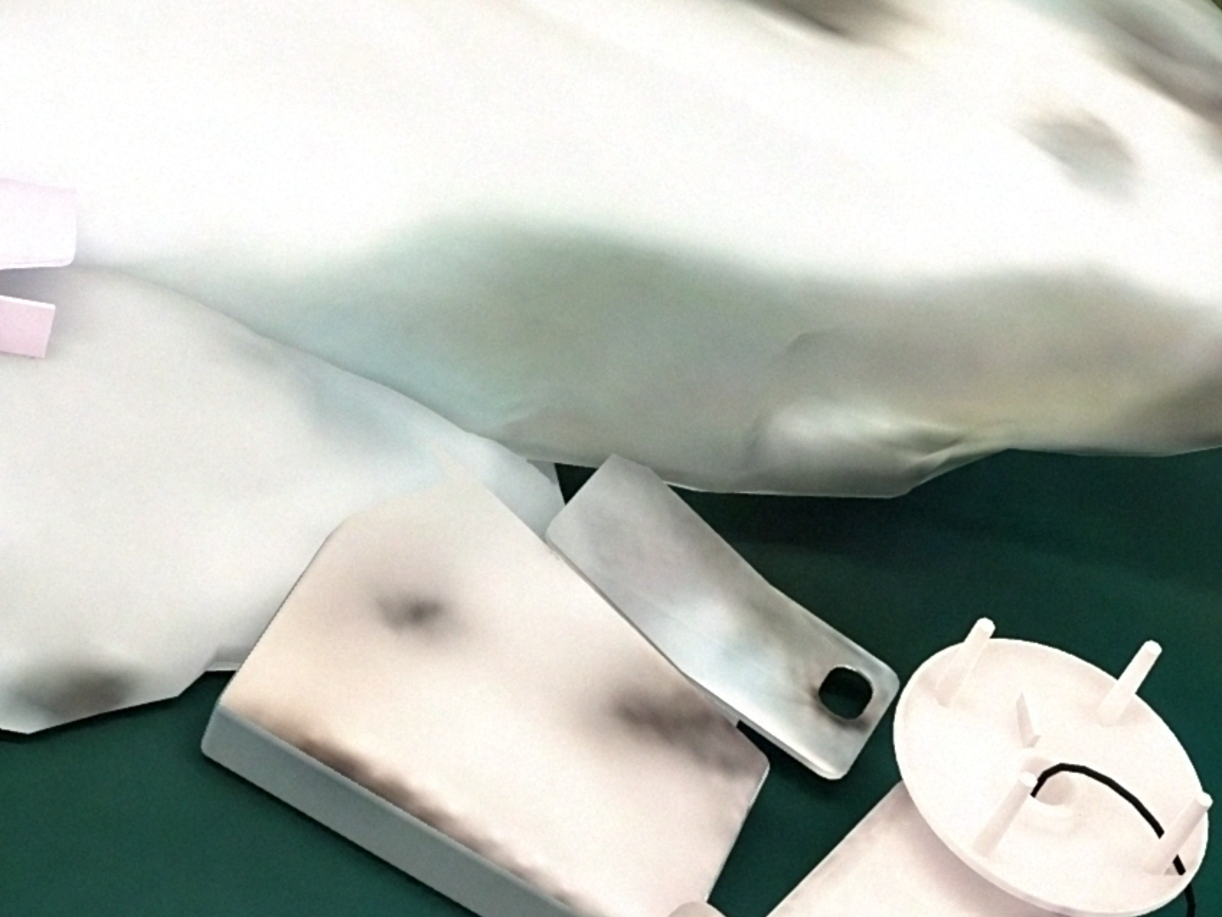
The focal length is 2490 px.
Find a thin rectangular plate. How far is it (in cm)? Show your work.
Position in the image: (774, 666)
Edges: (572, 497), (866, 741)
Apparent size = sqrt((866 - 572)**2 + (741 - 497)**2) = 382 px
Real size ~ 10.5 cm
Distance from the camera = focal length * real size / apparent size = 2490 * 10.5 / 382 = 68.4 cm
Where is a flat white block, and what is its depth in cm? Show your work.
Position in the image: (470, 760)
Edges: (297, 581), (723, 865)
Apparent size = sqrt((723 - 297)**2 + (865 - 581)**2) = 512 px
Real size ~ 13.0 cm
Distance from the camera = focal length * real size / apparent size = 2490 * 13.0 / 512 = 63.2 cm
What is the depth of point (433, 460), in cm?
68.6
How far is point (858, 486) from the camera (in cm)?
72.9
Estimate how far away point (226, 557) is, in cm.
63.7
